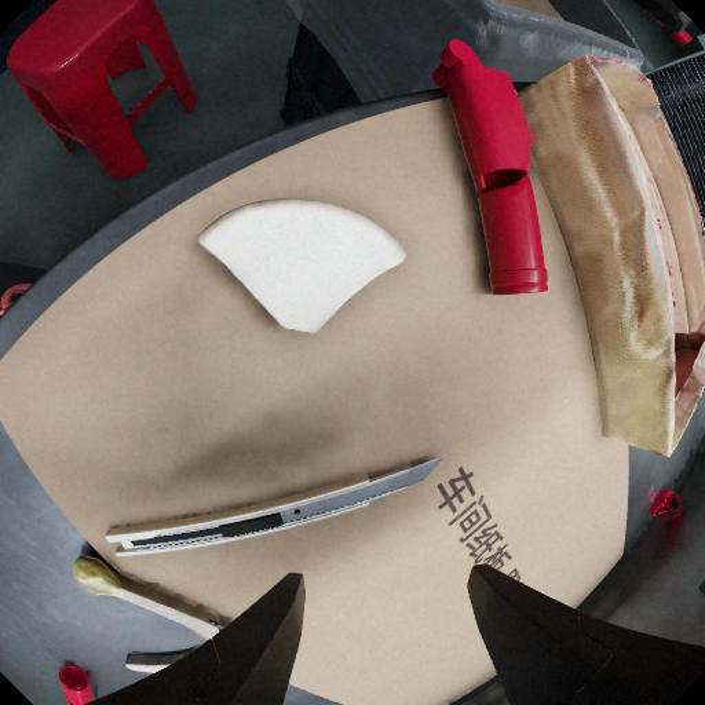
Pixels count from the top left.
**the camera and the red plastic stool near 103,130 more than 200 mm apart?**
Yep

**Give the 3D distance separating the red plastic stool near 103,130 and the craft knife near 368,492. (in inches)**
35.2

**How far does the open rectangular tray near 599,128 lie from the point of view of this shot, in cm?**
9.4

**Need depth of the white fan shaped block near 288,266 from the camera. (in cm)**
10.3

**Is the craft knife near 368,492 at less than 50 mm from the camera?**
Nope

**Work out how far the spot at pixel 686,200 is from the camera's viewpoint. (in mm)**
147

